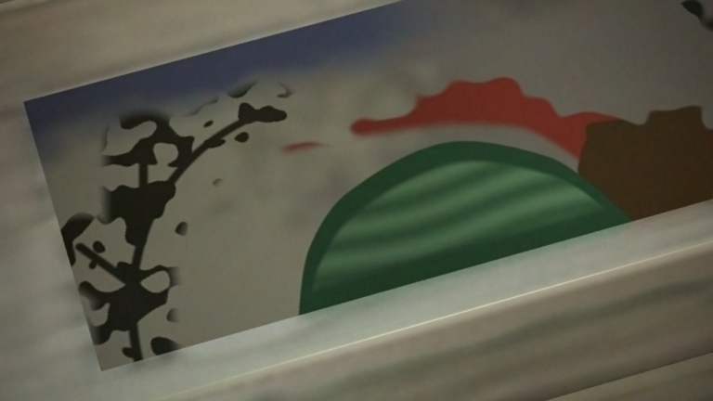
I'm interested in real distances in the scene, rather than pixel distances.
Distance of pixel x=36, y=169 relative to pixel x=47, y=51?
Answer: About 0.034m
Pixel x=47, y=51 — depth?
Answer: About 0.558m
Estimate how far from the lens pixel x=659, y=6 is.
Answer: About 0.553m
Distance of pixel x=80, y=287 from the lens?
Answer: About 0.515m
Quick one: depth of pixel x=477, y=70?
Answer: About 0.545m
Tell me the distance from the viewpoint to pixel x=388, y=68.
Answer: About 0.547m
